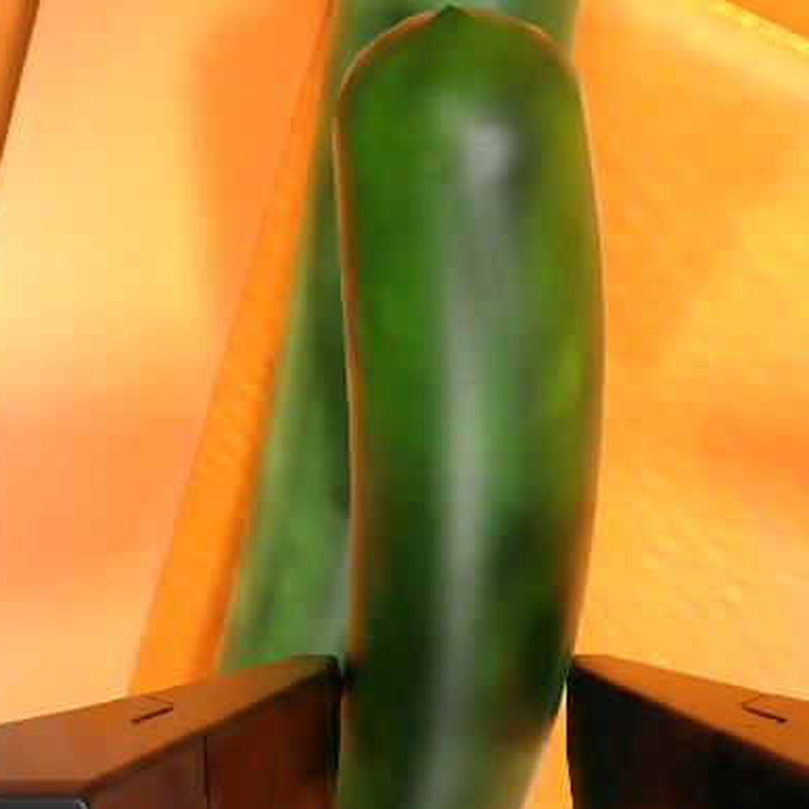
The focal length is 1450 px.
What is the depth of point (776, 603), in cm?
16.1
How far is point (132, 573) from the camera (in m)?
0.200
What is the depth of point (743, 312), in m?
0.147
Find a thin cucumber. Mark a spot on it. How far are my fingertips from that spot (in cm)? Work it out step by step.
Where the fingertips would meet: at (468, 691), depth ~ 14.6 cm
Thin cucumber: at (444, 642), depth ~ 12.7 cm
Forward = object depth - fingertip depth = 12.7 - 14.6 = -1.9 cm
Right of the fingertips ~ -0.3 cm
Down from the fingertips ~ -0.9 cm
Straight-line distance = sqrt(forward**2 + right**2 + down**2) = sqrt((-1.9)**2 + (-0.3)**2 + (-0.9)**2) = 2.1 cm
